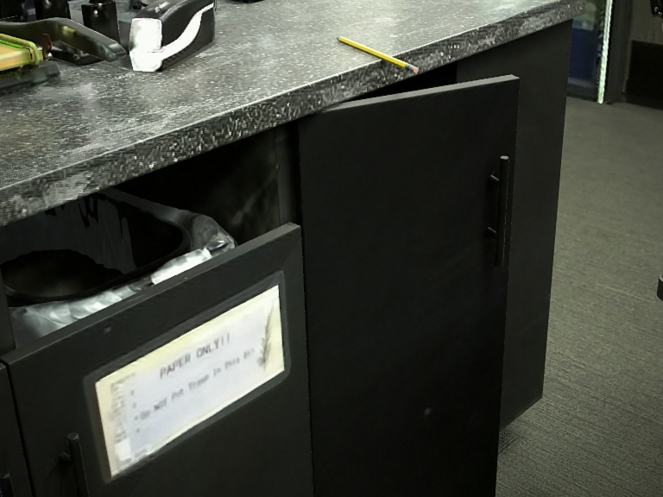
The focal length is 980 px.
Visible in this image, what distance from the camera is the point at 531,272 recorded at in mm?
1687

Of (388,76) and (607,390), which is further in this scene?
(607,390)

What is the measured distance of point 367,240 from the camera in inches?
49.37

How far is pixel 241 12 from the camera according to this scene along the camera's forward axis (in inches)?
57.41

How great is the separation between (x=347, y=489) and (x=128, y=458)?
0.421 metres

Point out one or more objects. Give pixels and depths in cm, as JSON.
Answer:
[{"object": "yellow pencil", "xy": [375, 53], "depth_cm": 121.2}, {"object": "open cabinet door", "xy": [432, 374], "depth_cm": 139.3}]

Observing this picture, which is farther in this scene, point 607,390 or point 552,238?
point 607,390

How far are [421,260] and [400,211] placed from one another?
8.3cm

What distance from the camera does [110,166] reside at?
94.6 centimetres

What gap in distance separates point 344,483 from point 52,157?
2.292 ft

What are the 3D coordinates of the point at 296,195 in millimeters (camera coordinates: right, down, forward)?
(-43, -65, 1202)

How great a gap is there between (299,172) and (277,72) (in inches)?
4.79

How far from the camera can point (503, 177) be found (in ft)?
4.143

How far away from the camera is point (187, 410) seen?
114.4cm

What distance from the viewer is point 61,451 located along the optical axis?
101.9cm

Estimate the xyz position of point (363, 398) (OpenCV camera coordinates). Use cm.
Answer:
(4.4, 20.7, 135.7)

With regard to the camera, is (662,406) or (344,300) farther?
(662,406)

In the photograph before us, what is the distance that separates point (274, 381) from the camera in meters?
1.250
